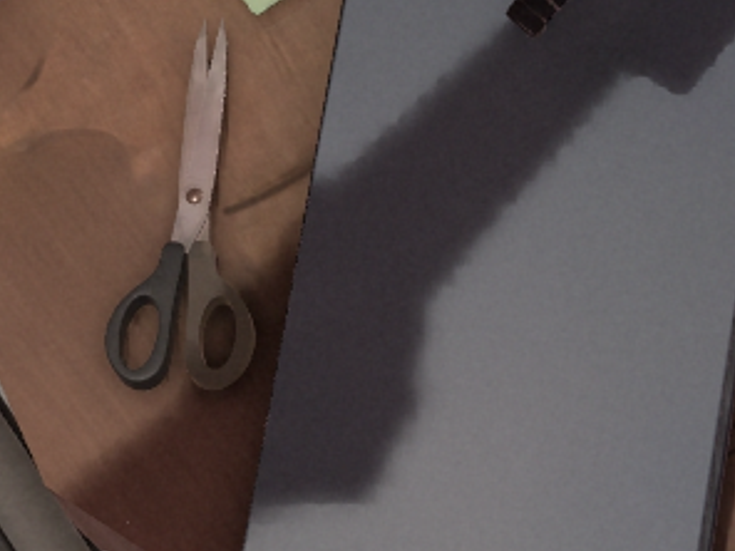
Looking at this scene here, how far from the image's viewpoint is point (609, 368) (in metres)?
2.244

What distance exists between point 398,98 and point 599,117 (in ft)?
0.341

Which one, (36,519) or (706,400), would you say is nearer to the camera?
(706,400)

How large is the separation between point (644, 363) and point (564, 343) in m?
0.041

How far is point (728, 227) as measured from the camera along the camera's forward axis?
225.7 cm

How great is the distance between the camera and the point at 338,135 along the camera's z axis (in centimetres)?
231.8

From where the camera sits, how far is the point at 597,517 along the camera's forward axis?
221.9cm

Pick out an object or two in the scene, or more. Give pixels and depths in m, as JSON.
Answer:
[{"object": "dark grey laptop", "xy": [564, 197], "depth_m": 2.280}, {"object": "large scissors", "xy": [175, 256], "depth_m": 2.324}]

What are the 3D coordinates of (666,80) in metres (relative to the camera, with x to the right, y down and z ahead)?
(0.149, -0.097, 2.291)

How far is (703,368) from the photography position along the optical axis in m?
2.234

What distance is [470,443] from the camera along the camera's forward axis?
7.369 ft

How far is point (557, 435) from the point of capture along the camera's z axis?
2238 millimetres

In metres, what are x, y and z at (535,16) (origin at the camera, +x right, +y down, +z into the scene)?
(0.083, -0.128, 2.280)

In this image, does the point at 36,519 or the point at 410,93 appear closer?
the point at 410,93

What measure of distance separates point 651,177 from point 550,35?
0.095m

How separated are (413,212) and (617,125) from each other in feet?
0.361

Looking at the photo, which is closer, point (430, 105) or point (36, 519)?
point (430, 105)

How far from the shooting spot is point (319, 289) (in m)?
2.291
